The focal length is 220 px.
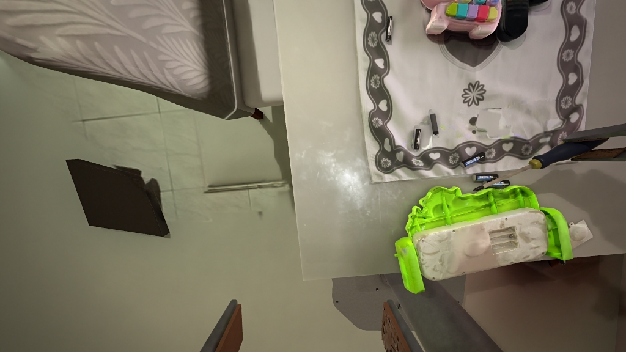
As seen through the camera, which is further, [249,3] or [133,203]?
[133,203]

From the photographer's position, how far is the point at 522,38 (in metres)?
0.451

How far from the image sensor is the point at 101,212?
126.0cm

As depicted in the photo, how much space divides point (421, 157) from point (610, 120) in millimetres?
403

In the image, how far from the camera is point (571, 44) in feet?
1.482

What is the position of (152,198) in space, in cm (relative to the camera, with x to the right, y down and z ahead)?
(-92.4, 13.2, 128.8)

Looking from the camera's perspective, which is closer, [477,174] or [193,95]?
[477,174]

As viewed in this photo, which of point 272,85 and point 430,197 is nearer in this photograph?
point 430,197

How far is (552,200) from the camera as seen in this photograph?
49.7 centimetres

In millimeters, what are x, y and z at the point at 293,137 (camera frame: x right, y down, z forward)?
(-43, -82, 480)

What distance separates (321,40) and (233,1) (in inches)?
18.03

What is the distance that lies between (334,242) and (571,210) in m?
0.534

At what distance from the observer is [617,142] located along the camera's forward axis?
0.479 m

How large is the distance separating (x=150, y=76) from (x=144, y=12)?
0.348 ft

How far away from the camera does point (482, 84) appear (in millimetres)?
463

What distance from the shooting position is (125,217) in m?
1.265

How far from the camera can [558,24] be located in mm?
447
